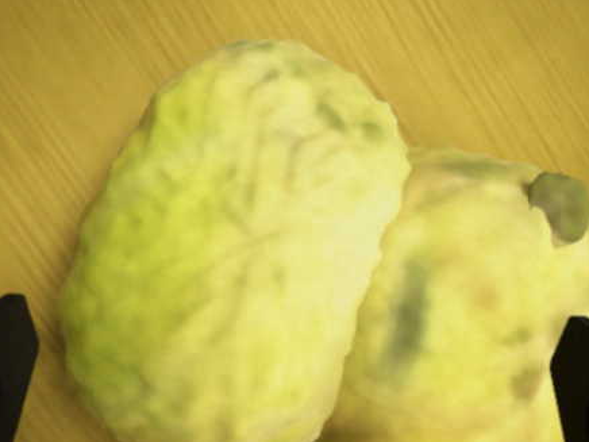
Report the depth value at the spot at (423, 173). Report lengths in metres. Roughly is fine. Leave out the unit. 0.19
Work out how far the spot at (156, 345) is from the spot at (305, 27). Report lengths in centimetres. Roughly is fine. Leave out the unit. 17
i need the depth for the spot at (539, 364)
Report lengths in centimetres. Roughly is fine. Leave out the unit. 19
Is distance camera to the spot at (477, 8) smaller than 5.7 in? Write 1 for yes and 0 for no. 0
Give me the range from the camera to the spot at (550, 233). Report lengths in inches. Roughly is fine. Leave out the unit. 7
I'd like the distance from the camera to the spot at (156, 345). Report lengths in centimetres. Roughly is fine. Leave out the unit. 16
